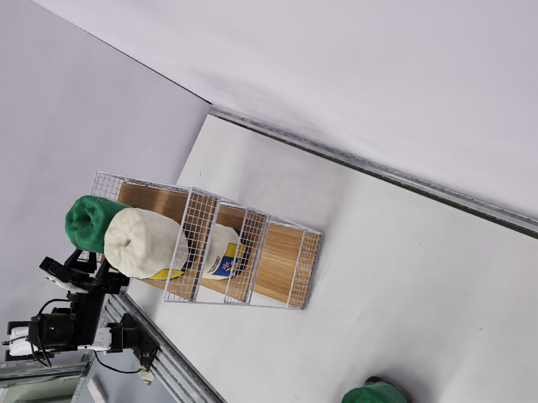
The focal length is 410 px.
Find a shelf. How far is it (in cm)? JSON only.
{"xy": [289, 279], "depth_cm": 105.7}
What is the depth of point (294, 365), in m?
1.01
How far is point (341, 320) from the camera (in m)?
0.96
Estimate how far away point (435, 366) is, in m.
0.82
